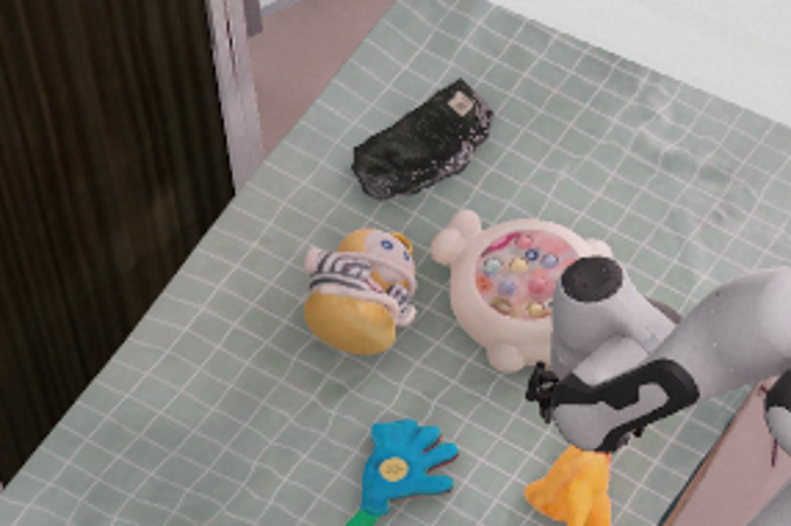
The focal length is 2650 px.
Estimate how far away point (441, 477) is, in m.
3.34
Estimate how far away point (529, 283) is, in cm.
342.4
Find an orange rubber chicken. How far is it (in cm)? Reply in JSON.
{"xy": [587, 480], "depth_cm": 327.2}
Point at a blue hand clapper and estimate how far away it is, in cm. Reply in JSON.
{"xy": [385, 474], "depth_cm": 334.6}
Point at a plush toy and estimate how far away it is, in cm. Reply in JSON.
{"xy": [347, 308], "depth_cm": 337.7}
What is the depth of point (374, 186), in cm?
355.2
